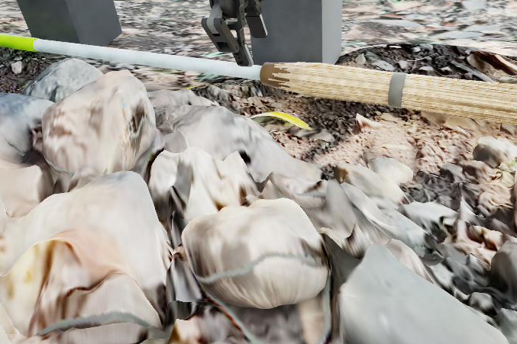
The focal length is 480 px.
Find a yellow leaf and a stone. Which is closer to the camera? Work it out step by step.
Yellow leaf: pixel (280, 117), depth ≈ 75.5 cm
Stone: pixel (86, 138), depth ≈ 46.8 cm
Depths: 46.8 < 75.5
Closer: stone
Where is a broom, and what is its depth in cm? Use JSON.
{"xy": [408, 93], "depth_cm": 71.0}
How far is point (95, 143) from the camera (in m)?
0.467
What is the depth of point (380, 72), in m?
0.745
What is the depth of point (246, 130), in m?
0.575
